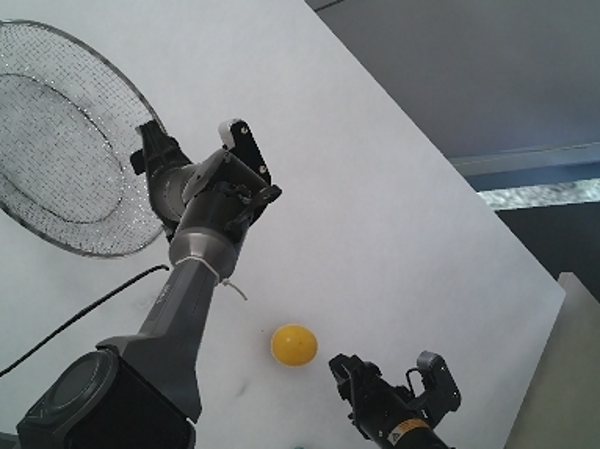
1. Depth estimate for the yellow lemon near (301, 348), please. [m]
Estimated at 1.18 m.
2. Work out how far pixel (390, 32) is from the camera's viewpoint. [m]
It's 1.95 m away.
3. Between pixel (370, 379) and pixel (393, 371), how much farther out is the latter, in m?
Close to 0.34 m.
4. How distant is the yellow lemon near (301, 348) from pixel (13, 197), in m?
About 0.42 m.
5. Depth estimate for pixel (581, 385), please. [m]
Approximately 1.66 m.
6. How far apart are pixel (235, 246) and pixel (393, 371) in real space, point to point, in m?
My estimate is 0.70 m.
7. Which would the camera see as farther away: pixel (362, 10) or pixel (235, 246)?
That's pixel (362, 10).
